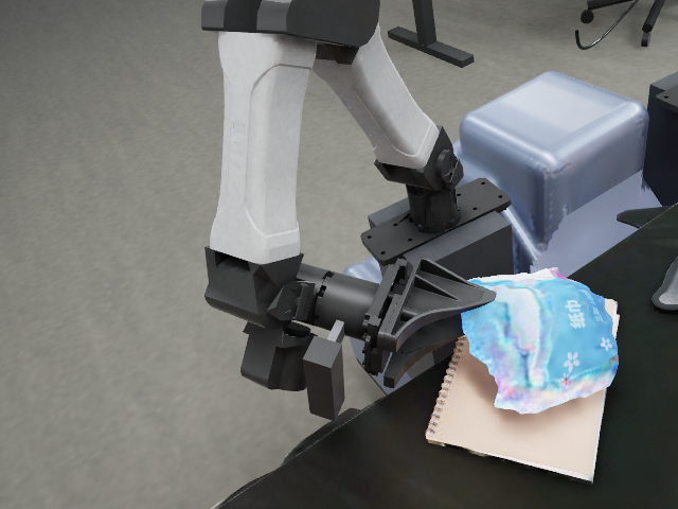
Need depth of the blue tissue pack at (x=569, y=354) from the camera.
Options: 54.3 cm | 27.8 cm
54.3 cm

From where the camera sits, does the surface at (x=617, y=321) lie nearer than the surface at (x=242, y=209)?
Options: No | Yes
No

what is distance of the surface at (x=283, y=261) to the camera
Options: 21.2 cm | 13.4 cm | 33.3 cm | 52.5 cm
52.5 cm

Need depth of the surface at (x=673, y=216) from the camera.
Options: 143.7 cm | 281.2 cm | 73.4 cm
73.4 cm

Find the depth of the surface at (x=336, y=87).
Options: 18.3 cm | 33.1 cm | 59.7 cm
59.7 cm

Find the distance between the surface at (x=393, y=364) and the camera.
Options: 57.9 cm | 277.3 cm | 606.8 cm | 126.7 cm
57.9 cm

